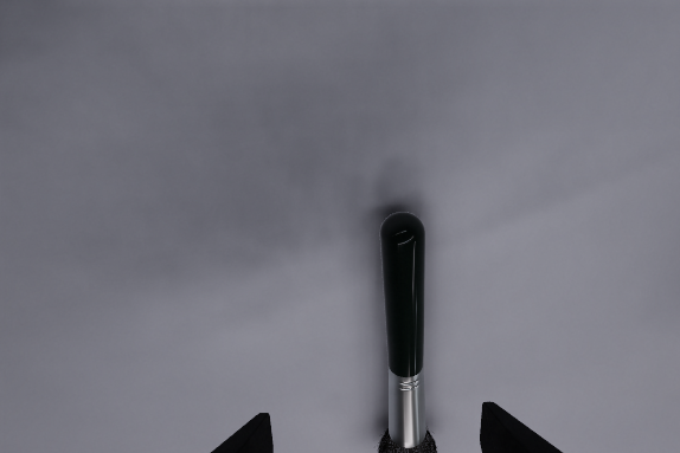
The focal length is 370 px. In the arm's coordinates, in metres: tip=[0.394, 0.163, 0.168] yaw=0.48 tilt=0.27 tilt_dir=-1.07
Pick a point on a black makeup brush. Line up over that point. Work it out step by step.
Black makeup brush: at (399, 286)
Spot straight below the gripper: (372, 278)
Error right in the image ~ 0.010 m
Error up in the image ~ 0.009 m (measured in the arm's xy plane; from this camera angle, the point appears below the landing spot)
Image right, in the arm's axes = (cos(yaw), sin(yaw)) = (cos(0.48), sin(0.48)) = (0.887, 0.462)
Image up, in the arm's axes = (-sin(yaw), cos(yaw)) = (-0.462, 0.887)
Move = error right * image right + error up * image up = 0.010 * (0.887, 0.462) + 0.009 * (-0.462, 0.887) = (0.005, 0.013) m
Target = tip + move = (0.394, 0.163) + (0.005, 0.013) = (0.399, 0.176) m
Length of the move = sqrt(0.005**2 + 0.013**2) = 0.014 m
Lined up already (within 0.02 m)? 0.014 < 0.02, so yes
